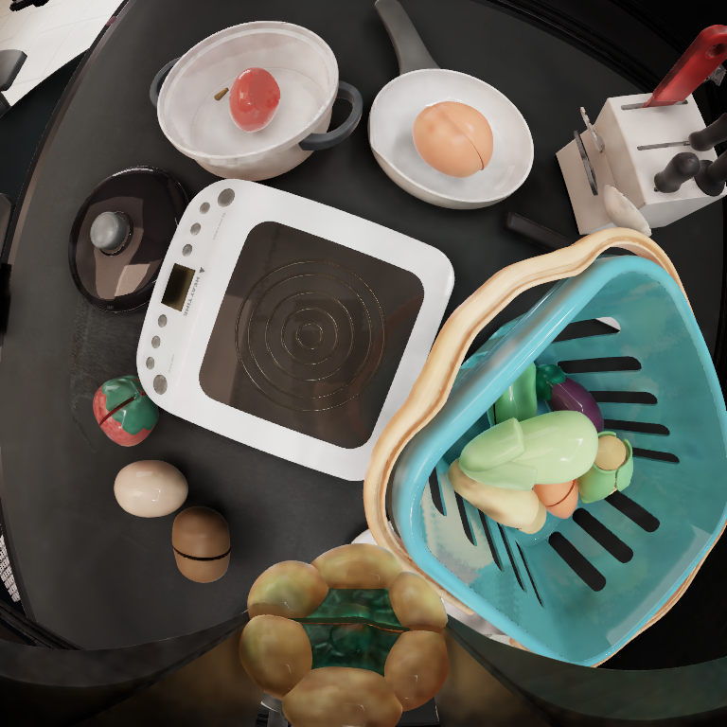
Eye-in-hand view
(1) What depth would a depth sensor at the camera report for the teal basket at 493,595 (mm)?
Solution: It's roughly 142 mm from the lens.
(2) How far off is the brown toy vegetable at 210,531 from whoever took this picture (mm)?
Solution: Around 214 mm.
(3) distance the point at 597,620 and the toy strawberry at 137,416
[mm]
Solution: Roughly 349 mm in a straight line.
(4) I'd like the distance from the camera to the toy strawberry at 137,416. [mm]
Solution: I'd say 200 mm.
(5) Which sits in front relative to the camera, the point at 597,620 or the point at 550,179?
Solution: That would be the point at 597,620.
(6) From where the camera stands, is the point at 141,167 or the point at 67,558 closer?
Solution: The point at 141,167 is nearer the lens.
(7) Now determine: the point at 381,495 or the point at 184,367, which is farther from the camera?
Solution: The point at 184,367, I'd say.
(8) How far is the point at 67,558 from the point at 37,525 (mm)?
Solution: About 47 mm.
